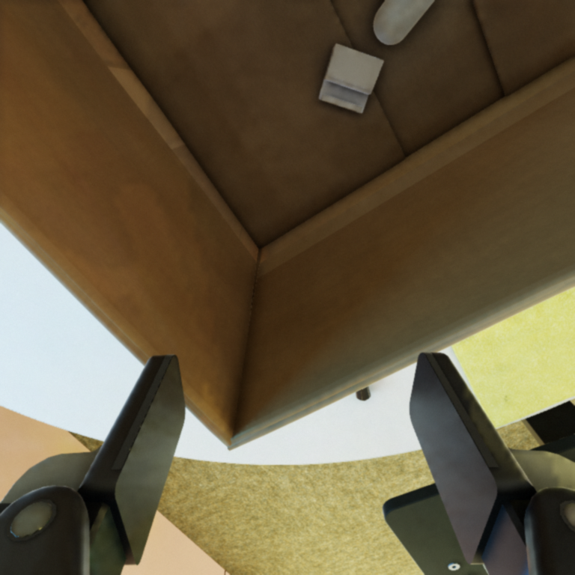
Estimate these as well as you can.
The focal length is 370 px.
the bracket L/R of the gripper - Right.
fingertips to the surface at column 24, row 230 - 10.9 centimeters.
tool tip to the surface at column 546, row 233 - 13.0 centimeters.
